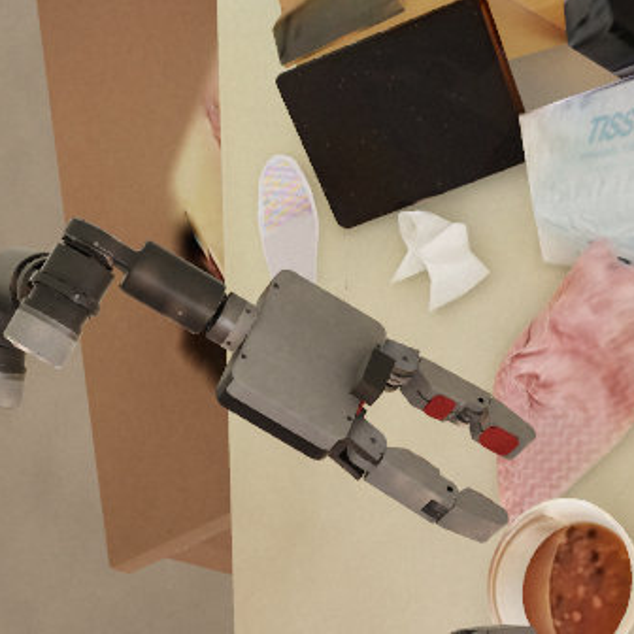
Operator: 0.3 metres wide hole, the black laptop located at (463, 125) pass or not
Answer yes or no.
Robot: Yes.
Operator: Between the black laptop located at (463, 125) and the crumpled white tissue located at (425, 244), what's the distance?
Robot: 0.12 metres.
Operator: Camera distance of the dark grey rectangular slab located at (321, 25)?
Robot: 2.05 metres.
